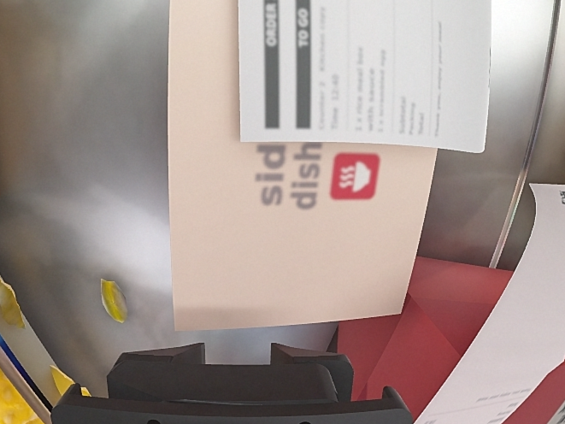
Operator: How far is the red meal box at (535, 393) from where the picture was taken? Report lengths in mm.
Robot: 174
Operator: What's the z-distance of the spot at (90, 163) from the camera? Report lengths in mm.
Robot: 200
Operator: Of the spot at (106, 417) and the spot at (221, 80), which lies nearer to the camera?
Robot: spot at (106, 417)
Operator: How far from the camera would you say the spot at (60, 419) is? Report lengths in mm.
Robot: 97
